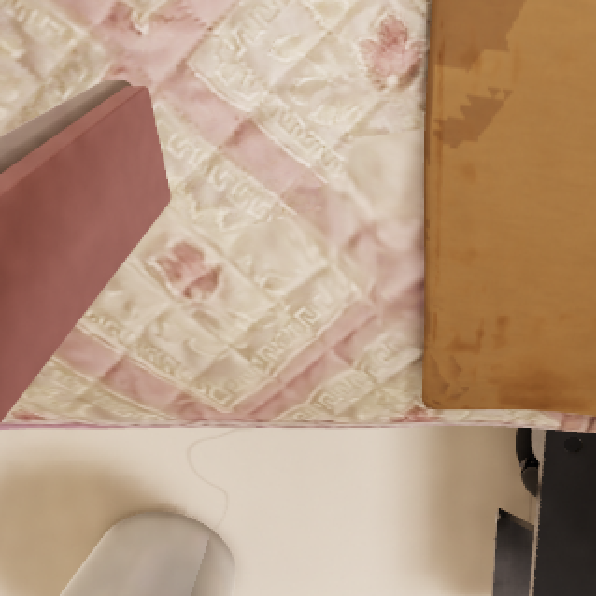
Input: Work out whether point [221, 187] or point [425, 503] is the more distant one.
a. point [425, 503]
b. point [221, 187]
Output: a. point [425, 503]
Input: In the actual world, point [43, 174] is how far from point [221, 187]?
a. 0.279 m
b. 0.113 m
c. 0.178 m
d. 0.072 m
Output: c. 0.178 m
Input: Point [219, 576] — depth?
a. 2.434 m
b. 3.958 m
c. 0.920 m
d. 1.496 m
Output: c. 0.920 m
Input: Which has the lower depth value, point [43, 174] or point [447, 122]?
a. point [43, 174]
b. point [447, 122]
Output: a. point [43, 174]
